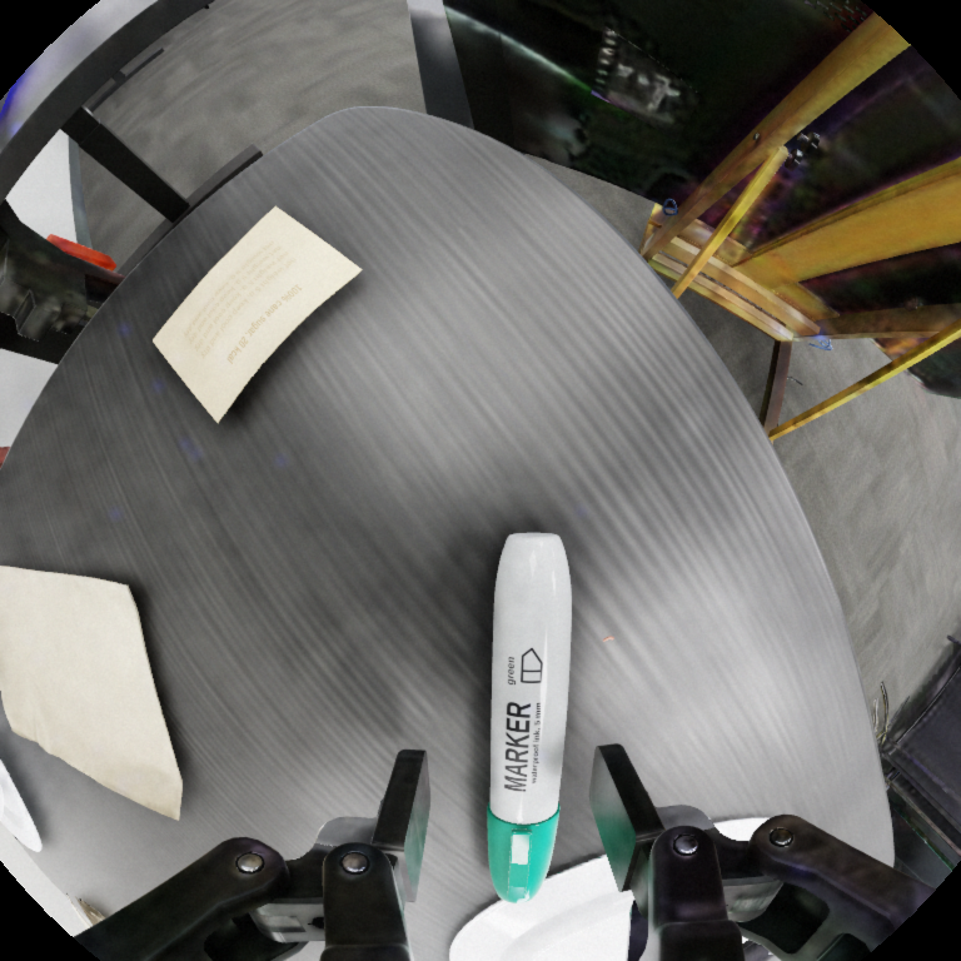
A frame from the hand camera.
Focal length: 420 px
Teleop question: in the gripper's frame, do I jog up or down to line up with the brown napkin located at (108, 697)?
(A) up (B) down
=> B
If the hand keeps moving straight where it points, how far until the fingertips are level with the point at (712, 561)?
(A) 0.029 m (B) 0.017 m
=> B
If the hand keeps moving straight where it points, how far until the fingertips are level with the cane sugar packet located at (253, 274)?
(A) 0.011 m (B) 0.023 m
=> A
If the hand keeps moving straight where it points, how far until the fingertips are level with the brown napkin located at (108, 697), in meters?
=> 0.016 m.
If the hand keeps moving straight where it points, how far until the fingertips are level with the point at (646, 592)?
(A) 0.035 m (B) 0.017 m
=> B
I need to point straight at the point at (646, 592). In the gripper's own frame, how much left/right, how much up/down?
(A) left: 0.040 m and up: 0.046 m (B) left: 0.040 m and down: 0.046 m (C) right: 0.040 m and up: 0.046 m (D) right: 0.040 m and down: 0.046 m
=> C
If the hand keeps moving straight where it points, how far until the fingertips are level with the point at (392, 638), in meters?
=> 0.017 m.
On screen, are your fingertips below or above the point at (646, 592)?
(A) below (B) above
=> A
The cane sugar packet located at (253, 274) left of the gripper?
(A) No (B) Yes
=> B
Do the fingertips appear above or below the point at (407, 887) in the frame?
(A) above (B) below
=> A
